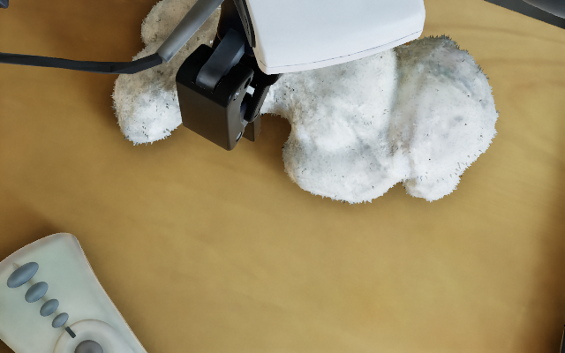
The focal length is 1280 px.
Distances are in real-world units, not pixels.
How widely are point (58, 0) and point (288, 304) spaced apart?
20.6cm

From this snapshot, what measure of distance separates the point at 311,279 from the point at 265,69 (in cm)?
22.8

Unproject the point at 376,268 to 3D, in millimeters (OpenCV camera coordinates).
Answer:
(50, 49, 683)

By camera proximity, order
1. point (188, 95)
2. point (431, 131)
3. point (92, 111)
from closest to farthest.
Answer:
1. point (188, 95)
2. point (431, 131)
3. point (92, 111)

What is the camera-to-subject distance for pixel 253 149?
2.260 ft

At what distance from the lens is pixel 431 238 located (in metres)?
0.691

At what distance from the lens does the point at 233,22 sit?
1.835 feet

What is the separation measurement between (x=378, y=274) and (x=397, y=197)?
44 millimetres

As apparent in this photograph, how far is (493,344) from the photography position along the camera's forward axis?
26.86 inches

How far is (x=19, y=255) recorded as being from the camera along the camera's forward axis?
2.073ft

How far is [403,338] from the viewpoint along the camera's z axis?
676 millimetres

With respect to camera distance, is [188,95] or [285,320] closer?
[188,95]

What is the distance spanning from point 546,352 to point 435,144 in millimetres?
136

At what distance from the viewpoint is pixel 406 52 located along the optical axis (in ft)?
2.162

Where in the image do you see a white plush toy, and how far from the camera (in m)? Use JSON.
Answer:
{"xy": [376, 137], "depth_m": 0.647}

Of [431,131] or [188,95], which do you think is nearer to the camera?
[188,95]

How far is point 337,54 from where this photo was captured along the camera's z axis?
1.531ft

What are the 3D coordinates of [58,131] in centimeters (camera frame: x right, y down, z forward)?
(-11.8, -2.4, 67.6)
